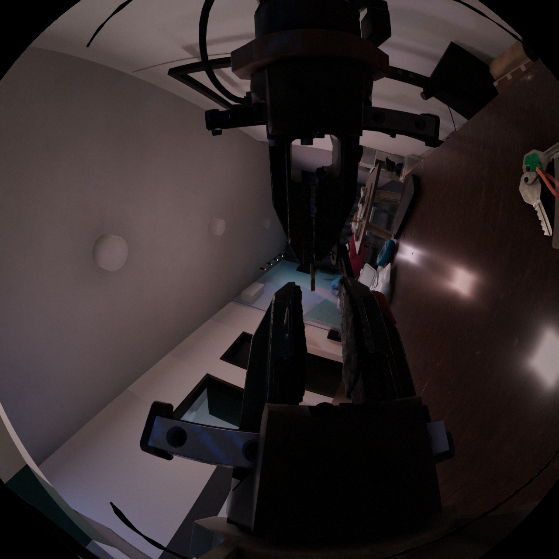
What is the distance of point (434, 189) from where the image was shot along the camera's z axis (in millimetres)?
329

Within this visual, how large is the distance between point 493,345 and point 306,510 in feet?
0.619

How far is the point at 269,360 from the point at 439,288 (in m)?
0.278

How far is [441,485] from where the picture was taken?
10.3cm

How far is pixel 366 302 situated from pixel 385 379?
31 mm

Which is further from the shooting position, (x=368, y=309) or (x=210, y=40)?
(x=210, y=40)

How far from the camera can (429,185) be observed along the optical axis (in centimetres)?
35.8

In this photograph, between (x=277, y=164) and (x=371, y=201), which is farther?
(x=371, y=201)

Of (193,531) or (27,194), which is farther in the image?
(27,194)

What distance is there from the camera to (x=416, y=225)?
405 millimetres

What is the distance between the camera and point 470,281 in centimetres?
18.4

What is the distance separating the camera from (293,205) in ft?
0.354

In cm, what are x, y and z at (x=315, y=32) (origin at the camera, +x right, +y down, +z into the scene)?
(1.3, -8.5, 4.8)

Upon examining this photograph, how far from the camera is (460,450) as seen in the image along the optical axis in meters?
0.109

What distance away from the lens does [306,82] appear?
63 mm

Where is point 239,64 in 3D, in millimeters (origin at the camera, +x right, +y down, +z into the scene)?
(-16, -89, 69)

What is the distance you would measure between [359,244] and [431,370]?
152.4 centimetres
